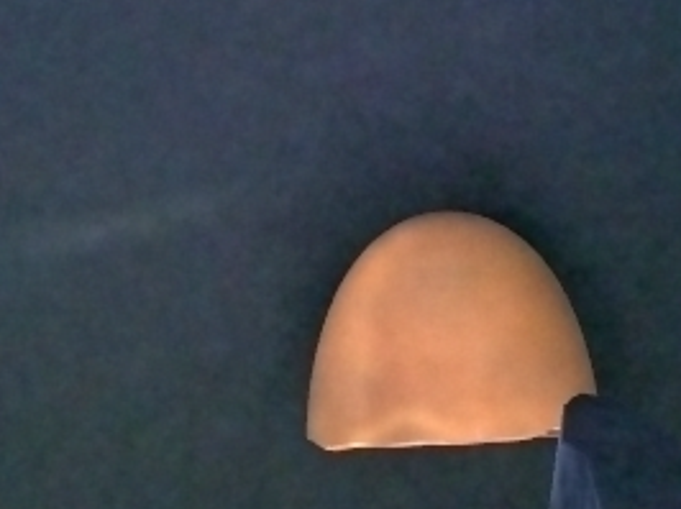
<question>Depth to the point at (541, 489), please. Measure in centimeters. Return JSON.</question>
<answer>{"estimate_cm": 30.7}</answer>
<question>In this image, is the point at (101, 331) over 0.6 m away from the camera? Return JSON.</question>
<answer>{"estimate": false}</answer>
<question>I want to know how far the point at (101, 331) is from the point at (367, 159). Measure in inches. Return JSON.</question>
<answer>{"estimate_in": 2.1}</answer>
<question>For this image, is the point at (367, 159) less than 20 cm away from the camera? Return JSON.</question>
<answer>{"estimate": false}</answer>
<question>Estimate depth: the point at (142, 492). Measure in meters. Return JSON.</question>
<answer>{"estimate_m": 0.307}</answer>
